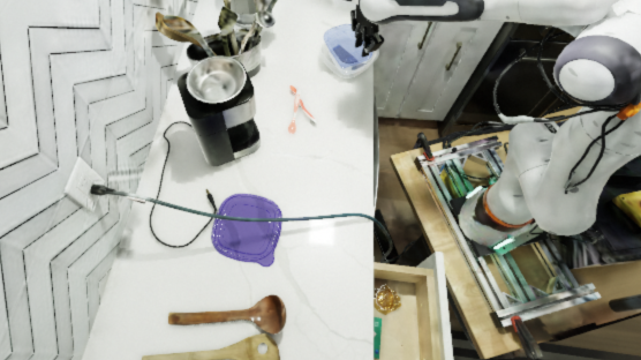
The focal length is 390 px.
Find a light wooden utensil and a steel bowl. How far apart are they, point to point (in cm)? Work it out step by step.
Light wooden utensil: at (247, 350), depth ≈ 84.6 cm
Steel bowl: at (219, 84), depth ≈ 91.1 cm
Difference in the image plane ≈ 59.1 cm
Depth difference = 91.1 − 84.6 = 6.5 cm
Straight-line distance = √(difference in the image plane² + depth difference²) = √(59.1² + 6.5²) = 59.5 cm
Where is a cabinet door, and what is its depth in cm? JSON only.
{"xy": [450, 39], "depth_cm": 154.8}
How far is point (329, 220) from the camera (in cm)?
99.0
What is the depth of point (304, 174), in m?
1.059
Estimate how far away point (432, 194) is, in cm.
120.1
